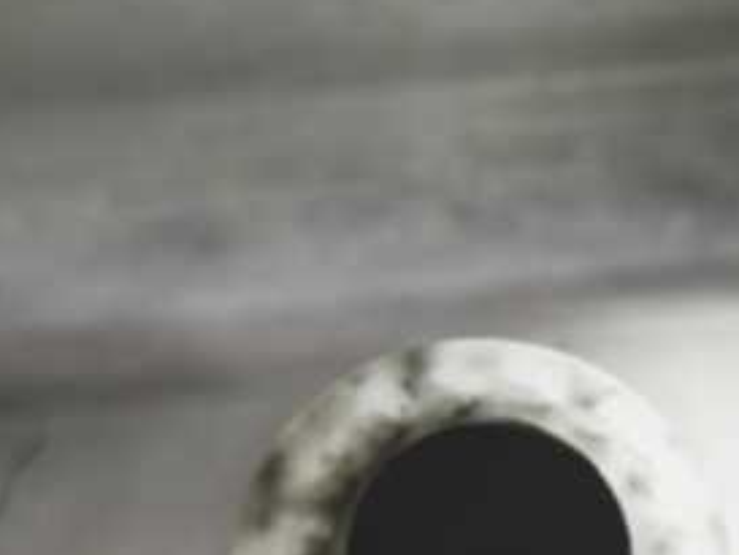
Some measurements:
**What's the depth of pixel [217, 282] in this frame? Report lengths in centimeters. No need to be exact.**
Depth: 22 cm.

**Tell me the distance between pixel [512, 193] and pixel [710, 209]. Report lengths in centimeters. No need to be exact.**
My estimate is 4 cm.

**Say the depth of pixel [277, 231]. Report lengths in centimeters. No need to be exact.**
It's about 22 cm away.

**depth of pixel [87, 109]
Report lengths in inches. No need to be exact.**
It's roughly 8 in from the lens.

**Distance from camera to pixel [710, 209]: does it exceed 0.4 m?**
No

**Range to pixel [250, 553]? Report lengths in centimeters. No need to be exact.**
Depth: 17 cm.

